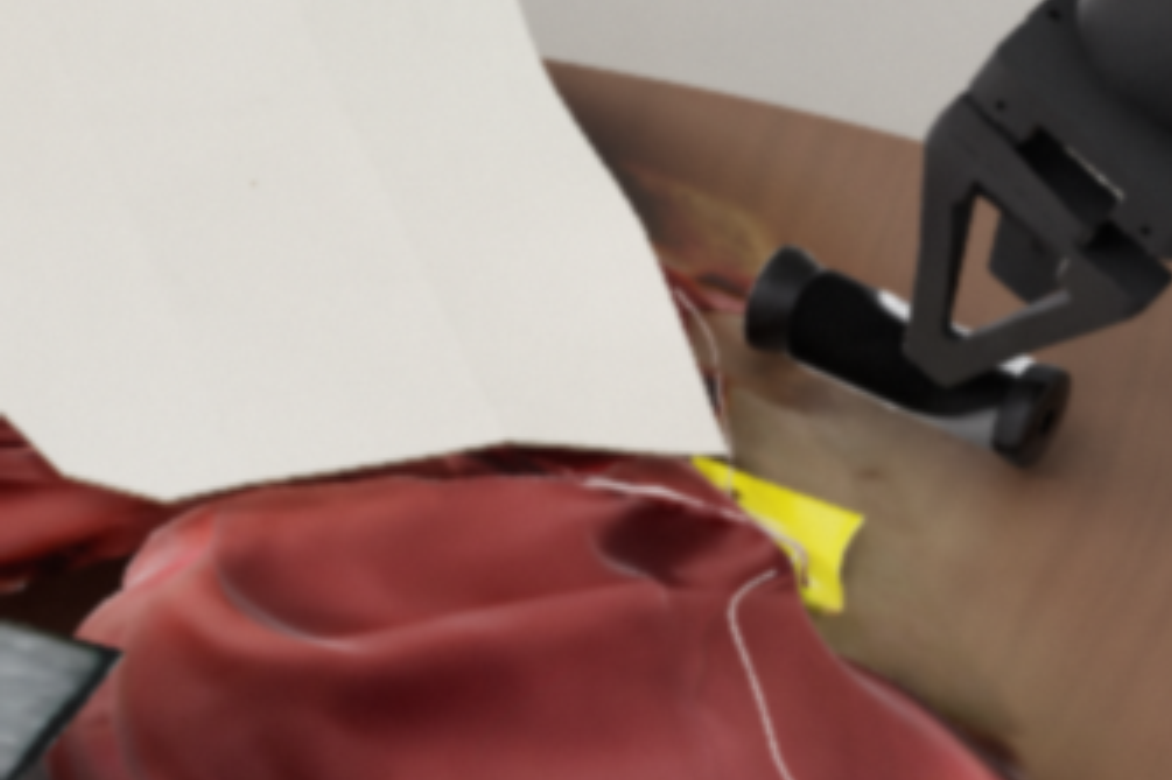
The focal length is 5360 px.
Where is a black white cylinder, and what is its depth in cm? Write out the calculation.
Location: (1012, 417)
Opposite edges: (752, 287), (1059, 429)
Apparent span = √((1059 − 752)² + (429 − 287)²) = 338 px
True span ≈ 8.6 cm
Depth = focal length × true span ÷ apparent span = 5360 × 8.6 ÷ 338 = 136.4 cm
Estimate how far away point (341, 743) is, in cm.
116.6
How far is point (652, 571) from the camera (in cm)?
124.0
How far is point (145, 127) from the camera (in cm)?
126.7
